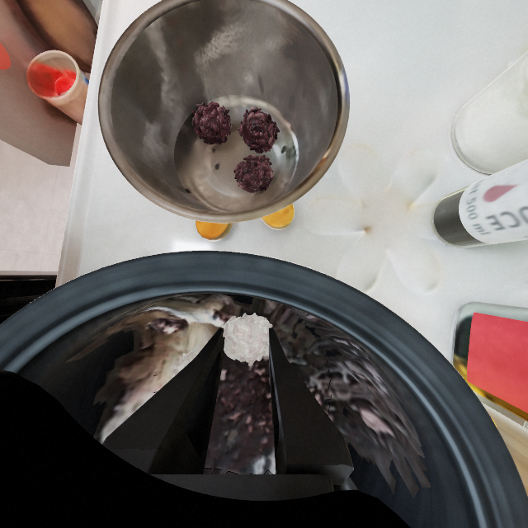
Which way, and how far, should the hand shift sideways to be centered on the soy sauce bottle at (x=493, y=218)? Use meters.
right by 0.203 meters
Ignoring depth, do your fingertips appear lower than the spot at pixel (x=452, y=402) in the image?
no
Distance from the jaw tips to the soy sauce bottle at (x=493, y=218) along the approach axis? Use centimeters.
roughly 5.9 centimeters
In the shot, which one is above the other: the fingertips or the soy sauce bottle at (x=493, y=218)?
the soy sauce bottle at (x=493, y=218)
